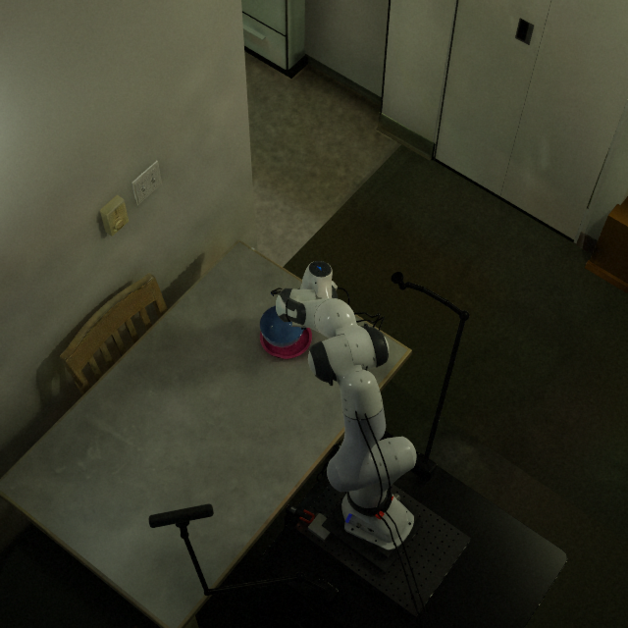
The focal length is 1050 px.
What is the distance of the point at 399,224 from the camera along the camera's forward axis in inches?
187.68

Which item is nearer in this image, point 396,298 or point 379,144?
point 396,298

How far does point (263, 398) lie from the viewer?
135.71 inches

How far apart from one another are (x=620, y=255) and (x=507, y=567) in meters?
1.778

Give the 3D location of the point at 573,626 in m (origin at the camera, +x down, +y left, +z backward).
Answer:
(1.137, -0.944, -3.819)

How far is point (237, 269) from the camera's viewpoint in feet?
12.191

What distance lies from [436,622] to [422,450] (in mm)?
1148

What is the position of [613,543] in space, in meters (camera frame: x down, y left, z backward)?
(0.870, -1.138, -3.986)

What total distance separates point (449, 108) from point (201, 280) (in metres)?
1.581

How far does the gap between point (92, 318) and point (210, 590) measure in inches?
39.86

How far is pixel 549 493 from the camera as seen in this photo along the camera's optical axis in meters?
4.090

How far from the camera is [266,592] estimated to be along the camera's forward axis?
3872 mm

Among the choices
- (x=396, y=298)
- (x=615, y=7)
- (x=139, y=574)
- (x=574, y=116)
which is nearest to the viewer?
(x=139, y=574)

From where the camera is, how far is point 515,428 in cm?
423.5

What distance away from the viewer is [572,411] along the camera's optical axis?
4277 mm

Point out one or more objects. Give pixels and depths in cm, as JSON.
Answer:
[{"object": "wooden chair", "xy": [105, 320], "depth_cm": 346.1}]

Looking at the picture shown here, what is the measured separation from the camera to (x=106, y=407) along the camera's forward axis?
3.424 m

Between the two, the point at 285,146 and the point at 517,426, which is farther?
the point at 285,146
